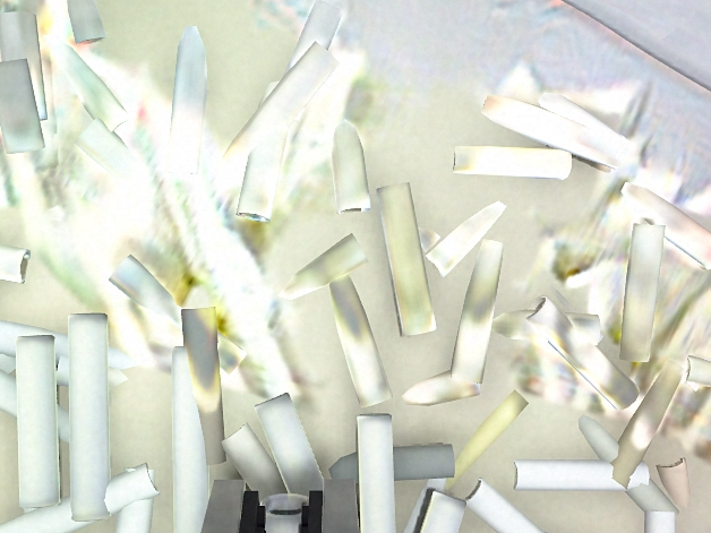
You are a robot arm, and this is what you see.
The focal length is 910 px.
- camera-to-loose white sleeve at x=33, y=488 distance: 18 centimetres.
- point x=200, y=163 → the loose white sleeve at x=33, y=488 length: 7 centimetres.
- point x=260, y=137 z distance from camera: 18 centimetres.
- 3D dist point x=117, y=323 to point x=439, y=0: 9 centimetres.
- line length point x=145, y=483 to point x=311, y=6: 10 centimetres.
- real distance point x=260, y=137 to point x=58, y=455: 8 centimetres.
